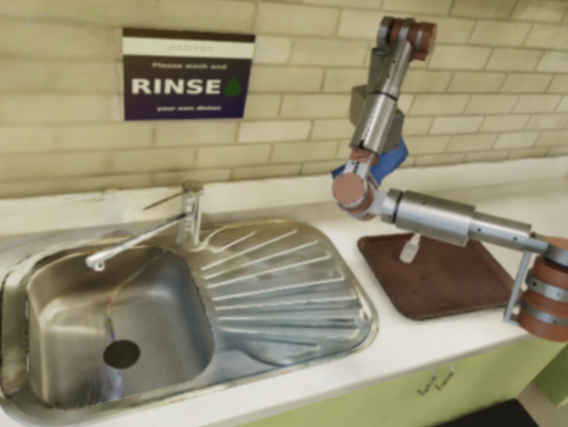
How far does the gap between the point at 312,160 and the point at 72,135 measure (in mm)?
645

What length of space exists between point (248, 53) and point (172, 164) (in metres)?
0.333

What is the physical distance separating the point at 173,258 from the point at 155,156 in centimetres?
25.9

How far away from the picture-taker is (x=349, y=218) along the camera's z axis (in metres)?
1.438

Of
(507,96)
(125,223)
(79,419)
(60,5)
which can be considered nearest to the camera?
(79,419)

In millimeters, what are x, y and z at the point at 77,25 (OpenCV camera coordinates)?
(-397, -361, 908)

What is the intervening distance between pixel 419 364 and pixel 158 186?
770 mm

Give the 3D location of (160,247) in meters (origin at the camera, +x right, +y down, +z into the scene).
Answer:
(-0.316, 0.087, 1.190)

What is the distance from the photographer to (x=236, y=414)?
88.1 centimetres

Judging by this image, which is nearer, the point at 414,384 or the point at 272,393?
the point at 272,393

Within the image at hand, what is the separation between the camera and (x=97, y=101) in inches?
39.99

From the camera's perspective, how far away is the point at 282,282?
1.175 meters

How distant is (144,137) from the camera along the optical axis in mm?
1114

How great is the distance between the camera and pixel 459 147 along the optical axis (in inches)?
62.64

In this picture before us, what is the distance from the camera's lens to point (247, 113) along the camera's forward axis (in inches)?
46.60

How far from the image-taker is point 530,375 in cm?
161.8

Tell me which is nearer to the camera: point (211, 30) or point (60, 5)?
point (60, 5)
